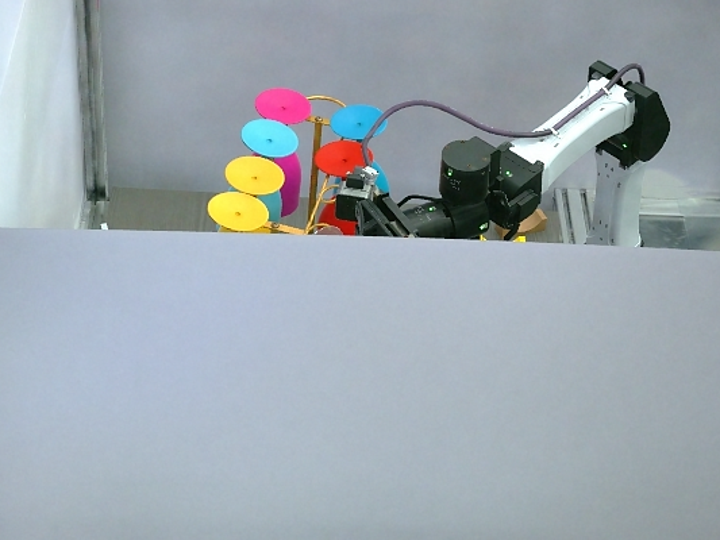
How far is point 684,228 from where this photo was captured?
2.654 m

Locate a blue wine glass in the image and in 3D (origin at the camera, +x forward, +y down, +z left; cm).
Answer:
(255, 132), at (221.0, -17.8, 13.5)

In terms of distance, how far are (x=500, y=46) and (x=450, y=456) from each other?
51.94 inches

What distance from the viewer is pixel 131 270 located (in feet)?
3.907

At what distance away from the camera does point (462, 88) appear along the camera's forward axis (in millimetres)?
2591

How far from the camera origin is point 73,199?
8.334 ft

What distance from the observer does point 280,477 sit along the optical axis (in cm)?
133.2

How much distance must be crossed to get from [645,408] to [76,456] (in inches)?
17.23

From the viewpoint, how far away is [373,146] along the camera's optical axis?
2.661 metres

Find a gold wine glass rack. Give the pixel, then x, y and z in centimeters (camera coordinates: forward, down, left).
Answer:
(280,228), at (209.0, -5.1, 9.8)

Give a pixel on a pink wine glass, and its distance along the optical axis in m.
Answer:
(292, 108), 2.268 m

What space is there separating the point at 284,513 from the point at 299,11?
1.273 m

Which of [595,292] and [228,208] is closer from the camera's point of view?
[595,292]

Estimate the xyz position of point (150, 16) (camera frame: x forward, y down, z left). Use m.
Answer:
(2.496, -0.372, 0.308)

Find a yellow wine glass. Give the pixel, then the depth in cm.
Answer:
(243, 180), 213.9 cm

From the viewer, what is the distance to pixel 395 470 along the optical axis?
1.330 metres

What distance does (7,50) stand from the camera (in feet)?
6.193

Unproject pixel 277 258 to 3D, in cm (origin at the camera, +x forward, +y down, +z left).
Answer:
(118.8, -0.8, 5.8)

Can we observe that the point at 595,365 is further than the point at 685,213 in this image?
No

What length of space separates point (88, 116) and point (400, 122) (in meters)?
0.478
